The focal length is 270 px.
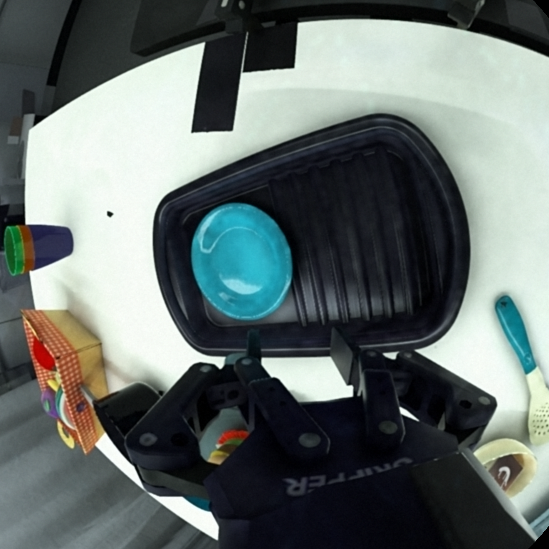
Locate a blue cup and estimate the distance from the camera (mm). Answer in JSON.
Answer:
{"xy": [55, 249], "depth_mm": 331}

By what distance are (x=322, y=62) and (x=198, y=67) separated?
0.128 metres

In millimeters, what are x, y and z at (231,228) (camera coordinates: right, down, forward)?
(-37, -39, 229)

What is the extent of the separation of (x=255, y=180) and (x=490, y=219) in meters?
0.179

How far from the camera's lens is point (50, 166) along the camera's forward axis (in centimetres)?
37.6

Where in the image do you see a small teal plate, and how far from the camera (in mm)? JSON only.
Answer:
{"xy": [229, 245], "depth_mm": 233}

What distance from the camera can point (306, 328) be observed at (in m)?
0.215

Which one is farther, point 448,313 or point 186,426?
point 448,313

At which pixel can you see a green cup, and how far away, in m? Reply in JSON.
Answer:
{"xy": [11, 249], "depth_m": 0.298}

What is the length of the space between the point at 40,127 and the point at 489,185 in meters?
0.756

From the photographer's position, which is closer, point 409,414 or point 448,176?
point 448,176

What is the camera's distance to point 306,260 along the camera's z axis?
0.210 metres

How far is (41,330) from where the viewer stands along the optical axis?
326mm

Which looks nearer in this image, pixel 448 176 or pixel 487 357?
pixel 448 176

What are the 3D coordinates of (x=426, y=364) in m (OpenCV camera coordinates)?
(0.073, 0.042, 0.112)

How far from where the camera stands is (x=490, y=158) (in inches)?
5.43

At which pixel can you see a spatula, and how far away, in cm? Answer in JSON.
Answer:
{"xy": [509, 319], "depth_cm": 14.6}

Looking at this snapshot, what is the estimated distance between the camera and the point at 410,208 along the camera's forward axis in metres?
0.170

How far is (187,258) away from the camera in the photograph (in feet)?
0.838

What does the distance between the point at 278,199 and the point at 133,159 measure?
19.4cm

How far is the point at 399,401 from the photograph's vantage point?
11.9cm
